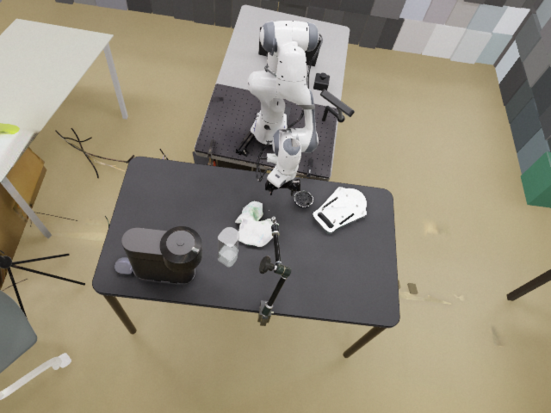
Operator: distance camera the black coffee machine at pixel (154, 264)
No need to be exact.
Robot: 1.7 m
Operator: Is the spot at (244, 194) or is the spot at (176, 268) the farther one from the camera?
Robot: The spot at (244, 194)
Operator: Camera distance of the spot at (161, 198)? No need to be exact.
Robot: 2.1 m
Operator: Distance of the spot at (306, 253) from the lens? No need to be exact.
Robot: 2.0 m
